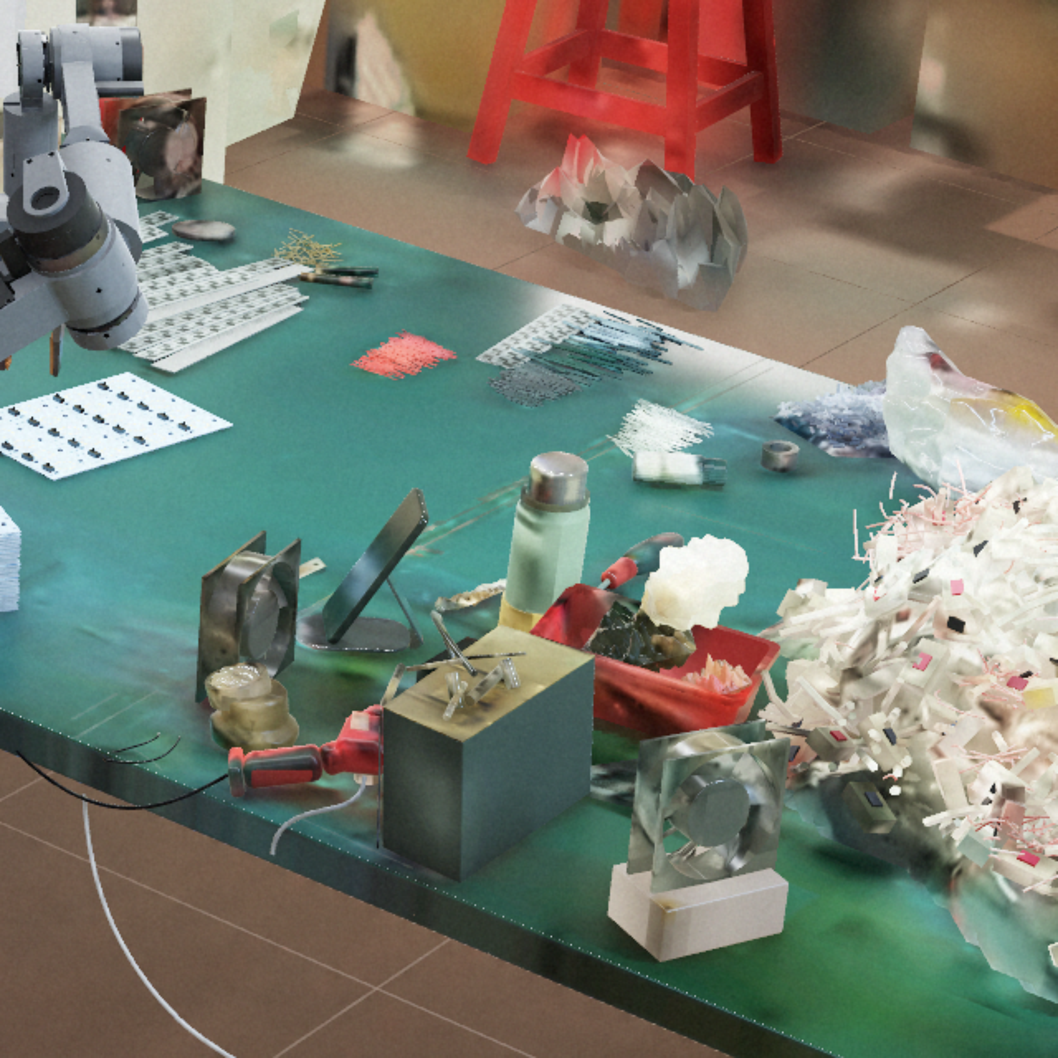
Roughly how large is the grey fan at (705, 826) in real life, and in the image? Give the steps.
Physical size ≈ 12.8 cm
Edge pixels: (700, 884), (716, 727)
Size in pixels = √((716 - 700)² + (884 - 727)²) = 158 px
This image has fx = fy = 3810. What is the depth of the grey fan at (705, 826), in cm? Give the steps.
Distance = focal length · physical size / size in pixels = 3810 · 12.8 / 158 = 308.7 cm
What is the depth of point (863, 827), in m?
3.213
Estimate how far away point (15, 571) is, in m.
3.487
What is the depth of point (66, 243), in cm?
288.7
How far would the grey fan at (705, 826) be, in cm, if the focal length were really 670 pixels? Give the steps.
Distance = focal length · physical size / size in pixels = 670 · 12.8 / 158 = 54.3 cm
